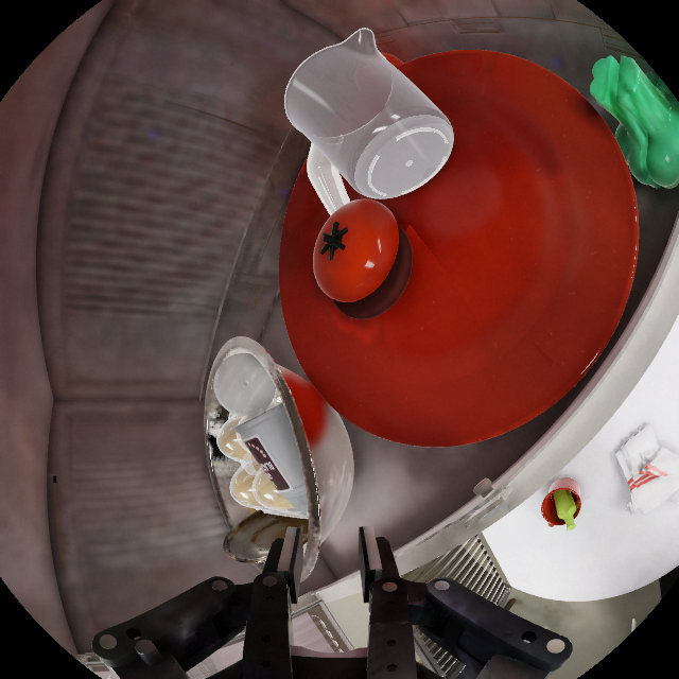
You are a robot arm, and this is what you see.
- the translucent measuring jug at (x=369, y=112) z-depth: 10.2cm
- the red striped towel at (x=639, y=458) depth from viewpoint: 30.9cm
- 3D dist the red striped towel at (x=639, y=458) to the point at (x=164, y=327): 83.8cm
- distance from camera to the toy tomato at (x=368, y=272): 15.0cm
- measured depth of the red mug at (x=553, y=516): 41.2cm
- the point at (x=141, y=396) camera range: 28.9cm
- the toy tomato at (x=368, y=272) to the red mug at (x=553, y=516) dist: 66.8cm
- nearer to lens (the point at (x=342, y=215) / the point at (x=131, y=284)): the point at (x=342, y=215)
